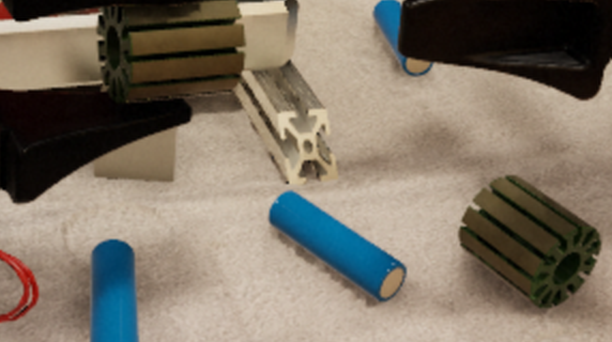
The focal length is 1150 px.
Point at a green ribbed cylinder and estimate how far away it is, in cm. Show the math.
Position in the image: (180, 41)
Edges: (98, 51), (243, 36)
Size in the image = √((243 - 98)² + (51 - 36)²) = 146 px
True size ≈ 5.5 cm
Distance = focal length · true size / size in the image = 1150 · 5.5 / 146 = 43.3 cm
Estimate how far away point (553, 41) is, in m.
0.410
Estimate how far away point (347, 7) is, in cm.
72.1
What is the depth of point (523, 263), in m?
0.462
